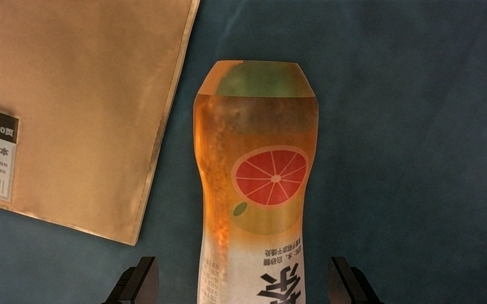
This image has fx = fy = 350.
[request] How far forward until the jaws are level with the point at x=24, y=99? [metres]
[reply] 0.050 metres
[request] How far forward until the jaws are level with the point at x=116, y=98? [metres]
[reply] 0.050 metres
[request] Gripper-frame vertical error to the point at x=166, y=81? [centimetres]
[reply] up 9.4 centimetres
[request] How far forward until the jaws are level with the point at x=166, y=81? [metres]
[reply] 0.050 metres
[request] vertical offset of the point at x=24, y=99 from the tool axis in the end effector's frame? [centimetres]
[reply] up 8.3 centimetres
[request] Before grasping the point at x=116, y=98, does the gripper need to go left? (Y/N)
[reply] Y
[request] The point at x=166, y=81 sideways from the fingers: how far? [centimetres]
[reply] left 4.7 centimetres
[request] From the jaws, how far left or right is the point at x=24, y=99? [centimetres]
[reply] left 13.4 centimetres
